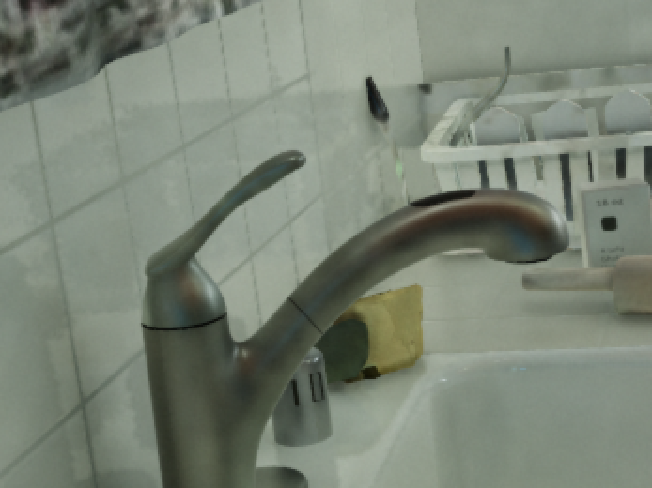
The faucet at (188,293) is at a depth of 35.2 inches.
From where the picture was taken, the spot at (271,45) is about 51.4 inches away.
The range from the camera to the spot at (183,72) is 43.4 inches.
Between the spot at (350,100) and the spot at (478,203), the nearer to the camera turns out to be the spot at (478,203).
